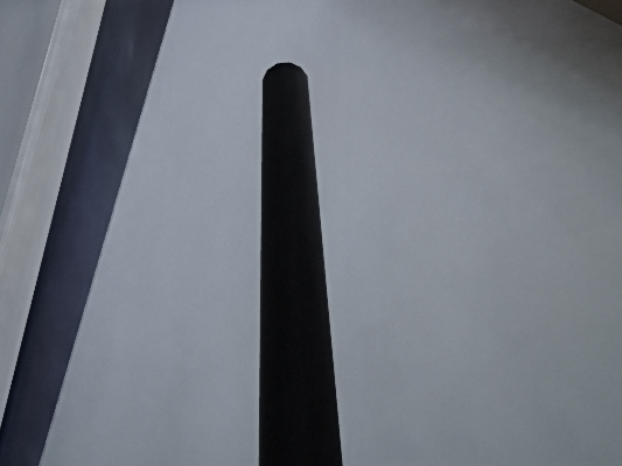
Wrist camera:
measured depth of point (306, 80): 17.9 centimetres
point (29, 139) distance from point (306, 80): 11.7 centimetres
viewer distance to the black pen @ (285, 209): 13.5 centimetres
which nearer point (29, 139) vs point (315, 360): point (315, 360)
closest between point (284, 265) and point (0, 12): point (284, 265)
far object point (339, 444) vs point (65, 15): point (65, 15)
